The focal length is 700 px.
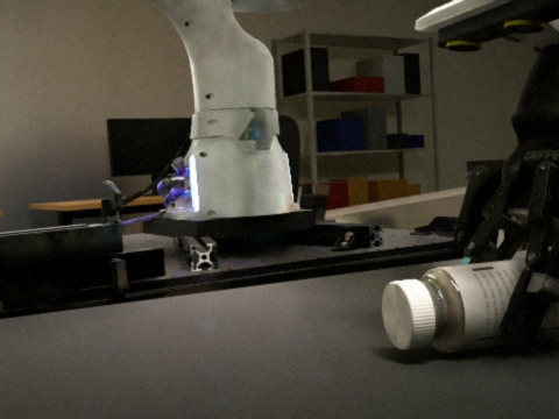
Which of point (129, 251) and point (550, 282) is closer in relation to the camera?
point (550, 282)

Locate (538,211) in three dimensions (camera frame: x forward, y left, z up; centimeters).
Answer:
(40.5, -14.9, -0.1)

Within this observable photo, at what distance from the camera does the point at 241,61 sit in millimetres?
906

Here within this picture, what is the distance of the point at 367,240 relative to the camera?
91.2 cm

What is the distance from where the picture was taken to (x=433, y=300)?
40.0 centimetres

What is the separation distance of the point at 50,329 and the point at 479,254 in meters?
0.33

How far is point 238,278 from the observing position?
0.79 metres

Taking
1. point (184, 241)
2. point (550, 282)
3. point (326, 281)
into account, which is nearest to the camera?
point (550, 282)

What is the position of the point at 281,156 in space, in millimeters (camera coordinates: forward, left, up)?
(964, -2, 73)

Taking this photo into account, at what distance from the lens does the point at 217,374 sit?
0.40 metres

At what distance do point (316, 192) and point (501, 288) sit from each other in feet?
3.22

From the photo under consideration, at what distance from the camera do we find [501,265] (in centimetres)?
42.1

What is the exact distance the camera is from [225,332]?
0.51 m

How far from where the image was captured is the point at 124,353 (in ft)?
1.51

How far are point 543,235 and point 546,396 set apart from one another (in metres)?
0.10

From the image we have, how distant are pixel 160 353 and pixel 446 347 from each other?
181 mm

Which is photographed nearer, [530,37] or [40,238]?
[530,37]
